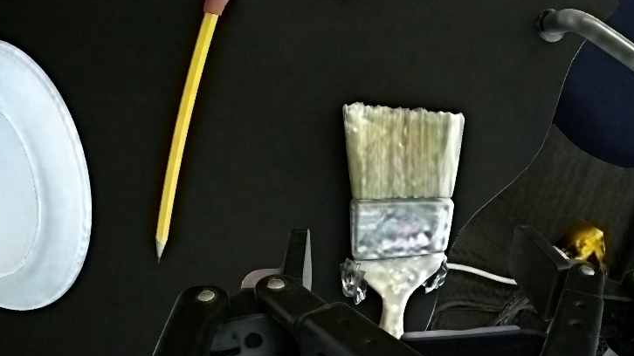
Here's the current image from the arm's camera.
Query: How far must the end effector move forward until its tips are level with the white plate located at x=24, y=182?
A. 1.9 inches
B. 1.1 inches
Result: A. 1.9 inches
Query: how much sideways and how much vertical for the gripper to target the white plate
A. right by 8.5 inches, then up by 0.6 inches
B. left by 8.5 inches, then up by 0.6 inches
Result: B. left by 8.5 inches, then up by 0.6 inches
Query: Gripper tips nearest to the paint brush located at x=402, y=233 or the yellow pencil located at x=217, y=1?
A. the yellow pencil
B. the paint brush
Result: B. the paint brush
